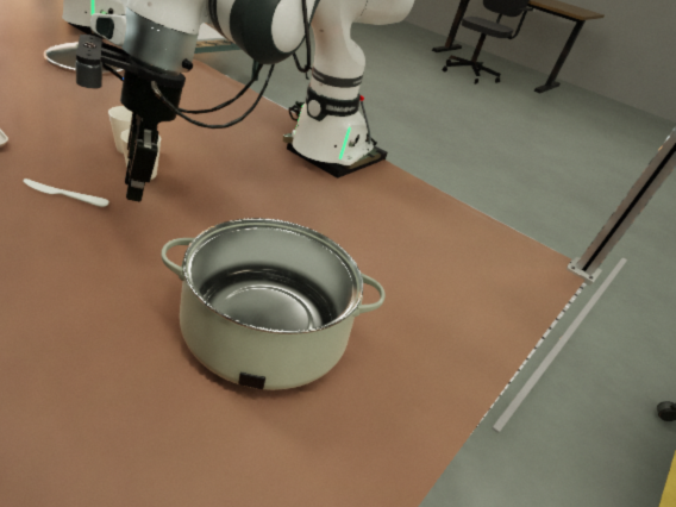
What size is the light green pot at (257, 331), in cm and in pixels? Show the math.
Physical span ~ 26.3 cm
Edge pixels: (180, 326), (366, 276)
Apparent span = sqrt((366 - 180)**2 + (326 - 276)**2) = 193 px
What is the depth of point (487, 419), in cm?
168.7
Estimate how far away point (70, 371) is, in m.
0.626
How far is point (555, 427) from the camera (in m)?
1.715
